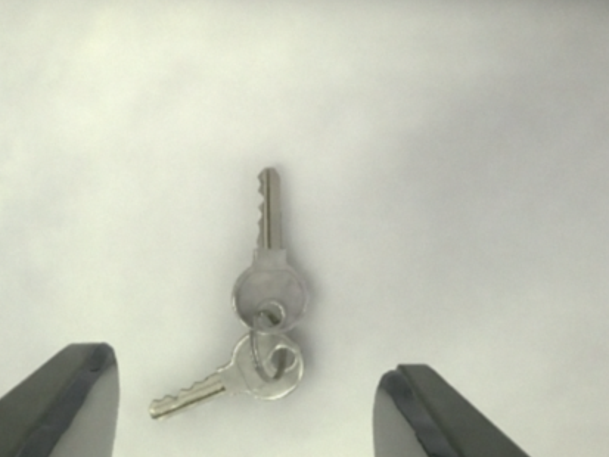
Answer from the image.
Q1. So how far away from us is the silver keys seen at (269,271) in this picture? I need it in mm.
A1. 245 millimeters

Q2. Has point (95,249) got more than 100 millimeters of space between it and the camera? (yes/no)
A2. yes

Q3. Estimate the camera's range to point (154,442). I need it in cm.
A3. 25 centimeters

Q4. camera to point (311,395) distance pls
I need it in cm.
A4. 25 centimeters

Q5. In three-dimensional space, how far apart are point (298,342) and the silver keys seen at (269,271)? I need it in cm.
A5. 2 centimeters

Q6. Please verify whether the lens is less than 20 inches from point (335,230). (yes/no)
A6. yes

